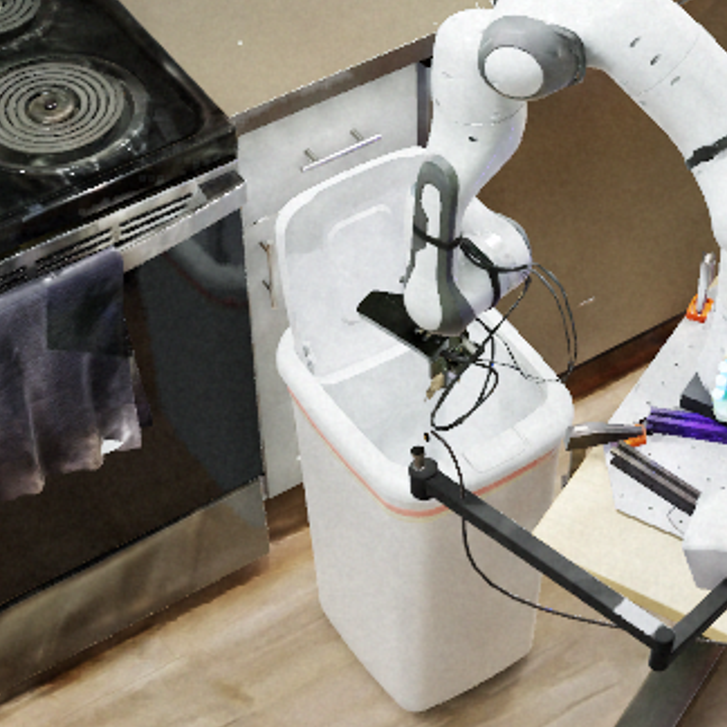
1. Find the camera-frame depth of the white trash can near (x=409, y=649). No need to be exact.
around 3.4 m
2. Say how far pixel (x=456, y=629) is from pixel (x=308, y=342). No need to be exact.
around 0.5 m
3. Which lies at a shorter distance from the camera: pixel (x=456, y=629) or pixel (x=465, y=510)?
pixel (x=465, y=510)
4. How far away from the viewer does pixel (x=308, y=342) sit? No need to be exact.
around 3.2 m
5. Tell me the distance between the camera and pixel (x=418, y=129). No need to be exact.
around 3.3 m
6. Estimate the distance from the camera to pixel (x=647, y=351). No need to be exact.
around 4.0 m
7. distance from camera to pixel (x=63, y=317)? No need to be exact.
around 3.0 m
